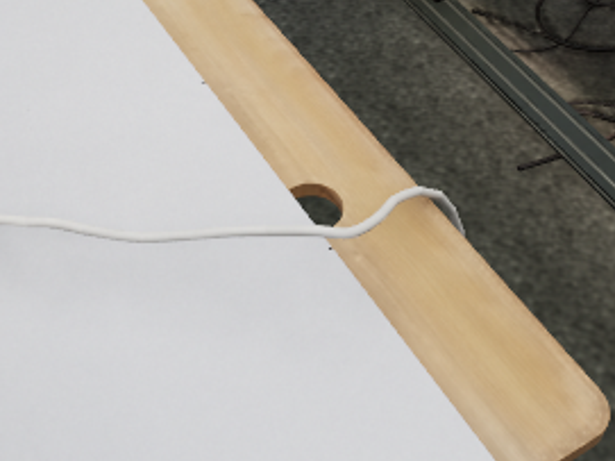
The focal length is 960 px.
distance from point <280, 121> to point <123, 248> (millimetres) = 181
point <407, 107> depth from viewpoint (millimetres) = 1687
camera-to-point <402, 196> distance (millimetres) = 679
point <405, 319> depth estimate (millimetres) = 668
